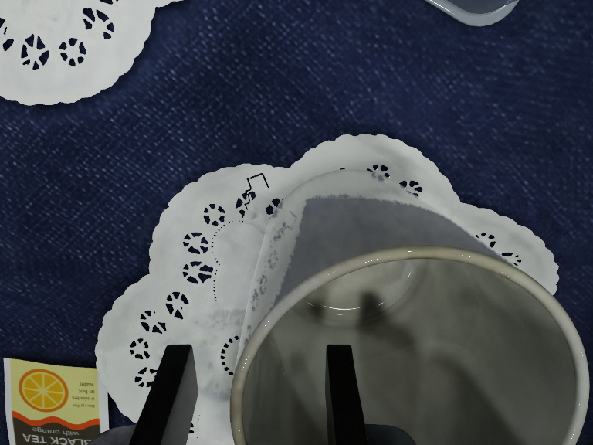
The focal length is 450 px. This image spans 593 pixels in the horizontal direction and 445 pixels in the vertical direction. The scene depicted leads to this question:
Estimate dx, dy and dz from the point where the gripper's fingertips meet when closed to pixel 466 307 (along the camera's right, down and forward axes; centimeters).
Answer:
(7.7, -1.1, 3.7)

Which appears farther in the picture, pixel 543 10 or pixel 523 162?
pixel 523 162

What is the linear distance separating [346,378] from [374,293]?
0.116 m

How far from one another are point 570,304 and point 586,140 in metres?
0.089

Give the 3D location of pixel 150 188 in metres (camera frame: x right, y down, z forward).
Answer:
(-0.072, -0.017, 0.220)

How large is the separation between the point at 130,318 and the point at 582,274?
240mm

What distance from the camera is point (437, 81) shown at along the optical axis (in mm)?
210

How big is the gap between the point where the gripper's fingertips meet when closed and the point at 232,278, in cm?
9.9

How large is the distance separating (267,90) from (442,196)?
0.321 ft

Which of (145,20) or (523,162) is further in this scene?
(523,162)

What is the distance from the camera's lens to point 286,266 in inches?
4.73

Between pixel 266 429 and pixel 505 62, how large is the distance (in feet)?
0.617

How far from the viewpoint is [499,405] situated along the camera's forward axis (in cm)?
14.1

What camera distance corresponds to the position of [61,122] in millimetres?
208

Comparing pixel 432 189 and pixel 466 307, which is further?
pixel 432 189

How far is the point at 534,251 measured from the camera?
0.219 meters

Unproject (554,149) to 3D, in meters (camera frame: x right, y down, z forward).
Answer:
(0.127, -0.036, 0.220)

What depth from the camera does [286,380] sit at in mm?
167

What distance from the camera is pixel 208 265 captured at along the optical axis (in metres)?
0.229

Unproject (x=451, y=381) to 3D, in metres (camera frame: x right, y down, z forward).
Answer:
(0.058, 0.059, 0.166)

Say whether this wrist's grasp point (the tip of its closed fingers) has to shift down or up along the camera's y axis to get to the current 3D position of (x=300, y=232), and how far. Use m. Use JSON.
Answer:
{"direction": "up", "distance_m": 0.041}

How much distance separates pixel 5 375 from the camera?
245 mm

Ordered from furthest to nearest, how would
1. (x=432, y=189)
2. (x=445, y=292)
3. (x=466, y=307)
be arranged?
(x=432, y=189) > (x=445, y=292) > (x=466, y=307)

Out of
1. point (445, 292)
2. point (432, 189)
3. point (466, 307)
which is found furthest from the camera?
point (432, 189)

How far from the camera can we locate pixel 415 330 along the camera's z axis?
20.3cm

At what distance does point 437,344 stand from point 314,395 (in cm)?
5.6

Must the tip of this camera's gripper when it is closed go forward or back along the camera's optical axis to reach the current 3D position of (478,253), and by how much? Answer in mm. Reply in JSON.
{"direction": "back", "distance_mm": 35}
